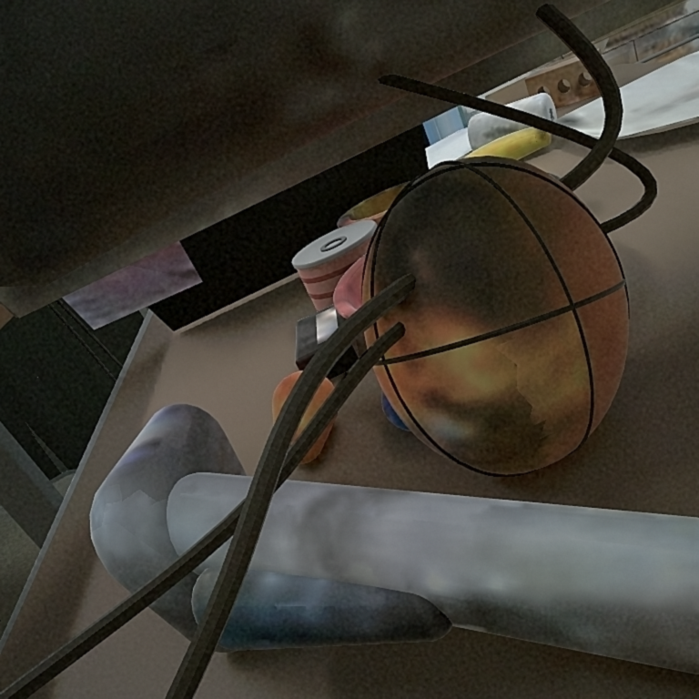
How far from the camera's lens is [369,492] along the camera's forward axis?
0.196 m

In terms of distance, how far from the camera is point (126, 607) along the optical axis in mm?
171

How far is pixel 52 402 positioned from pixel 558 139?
78.64 inches

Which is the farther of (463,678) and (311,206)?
(311,206)

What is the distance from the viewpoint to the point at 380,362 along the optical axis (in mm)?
238

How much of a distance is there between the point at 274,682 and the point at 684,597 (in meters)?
0.155

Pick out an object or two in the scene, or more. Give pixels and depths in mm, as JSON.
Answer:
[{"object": "toy basketball", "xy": [532, 256], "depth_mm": 216}]

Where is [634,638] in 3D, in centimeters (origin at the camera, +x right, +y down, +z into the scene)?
(7.2, 7.3, 15.8)

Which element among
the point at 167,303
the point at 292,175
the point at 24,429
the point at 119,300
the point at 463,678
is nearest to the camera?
the point at 463,678

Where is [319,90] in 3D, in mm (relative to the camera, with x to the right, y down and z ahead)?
(-12, -108, 261)

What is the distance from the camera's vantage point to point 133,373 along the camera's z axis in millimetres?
619

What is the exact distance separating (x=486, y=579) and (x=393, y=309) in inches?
3.85

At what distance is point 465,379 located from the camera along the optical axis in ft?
0.721

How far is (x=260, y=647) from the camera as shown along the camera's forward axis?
0.202 metres

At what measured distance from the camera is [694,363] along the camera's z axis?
293 millimetres

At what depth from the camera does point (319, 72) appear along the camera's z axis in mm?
254

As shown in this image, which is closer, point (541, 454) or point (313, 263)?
point (541, 454)

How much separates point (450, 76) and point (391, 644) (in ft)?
0.830
